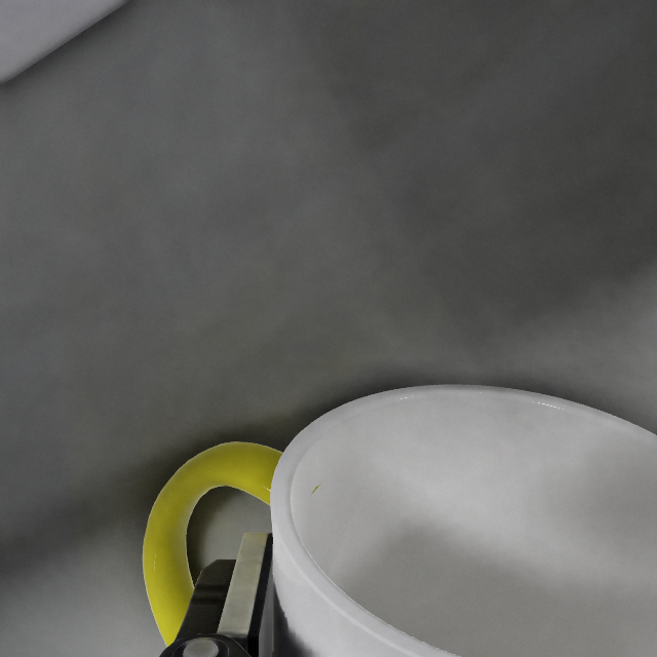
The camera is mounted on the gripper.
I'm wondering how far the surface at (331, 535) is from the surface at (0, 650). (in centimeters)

10.7 cm

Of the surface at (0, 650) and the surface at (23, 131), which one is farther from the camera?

The surface at (0, 650)

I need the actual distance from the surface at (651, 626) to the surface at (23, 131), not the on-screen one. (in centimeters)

16.1 cm

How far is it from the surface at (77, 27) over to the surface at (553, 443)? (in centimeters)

12.7 cm

